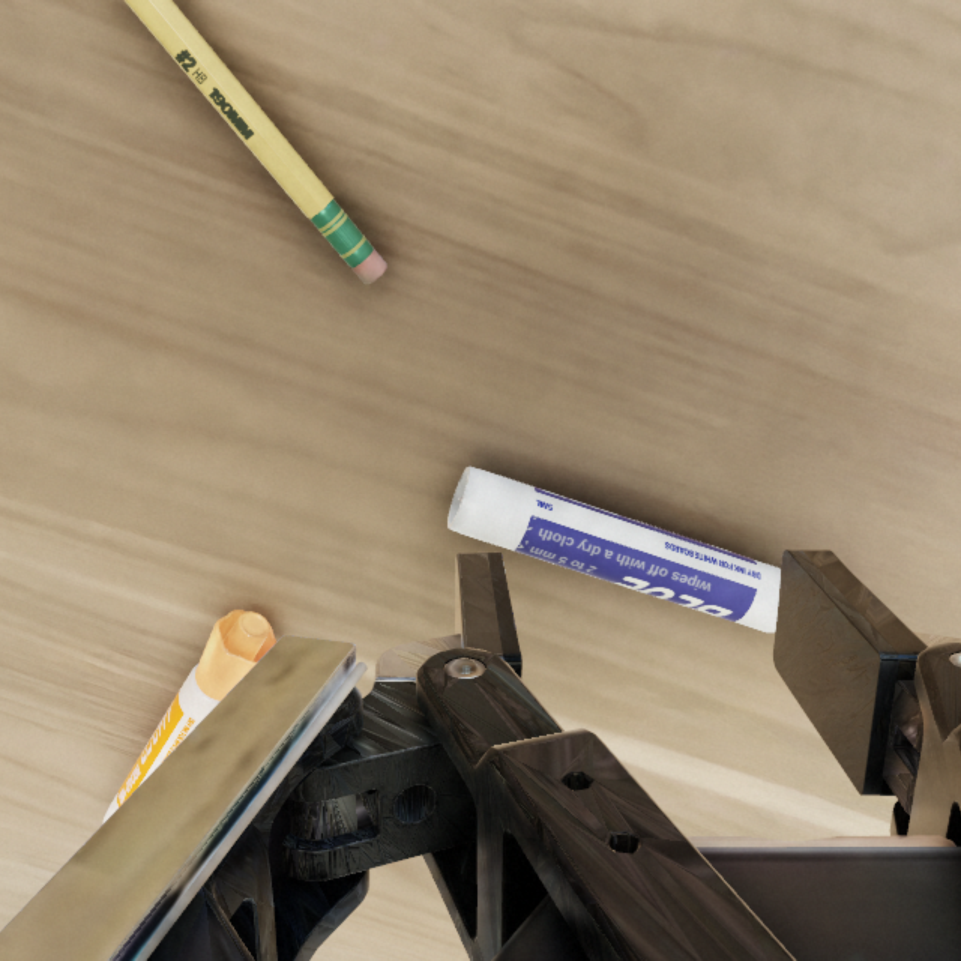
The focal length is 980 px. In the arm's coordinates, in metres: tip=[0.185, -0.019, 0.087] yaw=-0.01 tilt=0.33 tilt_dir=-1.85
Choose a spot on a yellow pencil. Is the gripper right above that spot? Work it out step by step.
Yellow pencil: pixel (320, 210)
Spot straight below the gripper: (607, 355)
Offset right in the image ≈ -0.065 m
Offset up in the image ≈ 0.037 m
Image right, in the arm's axes = (cos(yaw), sin(yaw)) = (cos(-0.01), sin(-0.01)) = (1.000, -0.010)
Image up, in the arm's axes = (-sin(yaw), cos(yaw)) = (0.010, 1.000)
Move = offset right * image right + offset up * image up = -0.065 * (1.000, -0.010) + 0.037 * (0.010, 1.000) = (-0.065, 0.038) m
New position = tip + move = (0.185, -0.019) + (-0.065, 0.038) = (0.120, 0.019) m
Length of the move = sqrt((-0.065)^2 + 0.038^2) = 0.075 m
Lined up (within 0.02 m)? 0.075 >= 0.02, so no
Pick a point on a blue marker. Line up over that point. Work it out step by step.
Blue marker: pixel (733, 592)
Spot straight below the gripper: (607, 355)
Offset right in the image ≈ 0.036 m
Offset up in the image ≈ -0.059 m
Image right, in the arm's axes = (cos(yaw), sin(yaw)) = (cos(-0.01), sin(-0.01)) = (1.000, -0.010)
Image up, in the arm's axes = (-sin(yaw), cos(yaw)) = (0.010, 1.000)
Move = offset right * image right + offset up * image up = 0.036 * (1.000, -0.010) + (-0.059) * (0.010, 1.000) = (0.035, -0.059) m
New position = tip + move = (0.185, -0.019) + (0.035, -0.059) = (0.220, -0.078) m
Length of the move = sqrt(0.035^2 + (-0.059)^2) = 0.069 m
Lined up before moving (within 0.02 m)? 0.069 >= 0.02, so no
